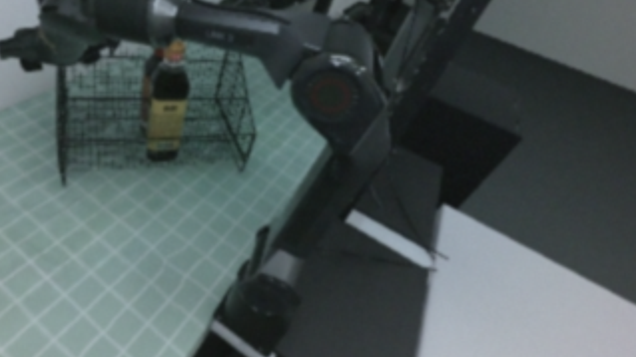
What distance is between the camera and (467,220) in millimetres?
952

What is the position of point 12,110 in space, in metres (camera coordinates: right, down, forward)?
(-0.651, -0.141, 0.654)

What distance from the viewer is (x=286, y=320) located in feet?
1.693

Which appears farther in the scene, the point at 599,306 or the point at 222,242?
the point at 599,306

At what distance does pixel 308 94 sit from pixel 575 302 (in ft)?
2.672

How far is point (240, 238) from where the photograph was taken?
0.689 m

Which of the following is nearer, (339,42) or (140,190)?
(339,42)

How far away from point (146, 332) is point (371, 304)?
0.355m

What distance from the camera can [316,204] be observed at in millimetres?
396

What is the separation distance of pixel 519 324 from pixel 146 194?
2.278 feet

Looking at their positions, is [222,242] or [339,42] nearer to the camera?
[339,42]

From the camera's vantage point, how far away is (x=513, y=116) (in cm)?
159.6

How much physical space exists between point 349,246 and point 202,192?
0.294 metres

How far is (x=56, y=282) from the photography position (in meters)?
0.501

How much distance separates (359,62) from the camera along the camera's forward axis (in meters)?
0.273

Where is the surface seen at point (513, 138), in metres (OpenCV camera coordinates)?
(0.627, -0.163, 1.504)

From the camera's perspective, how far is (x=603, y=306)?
3.015ft

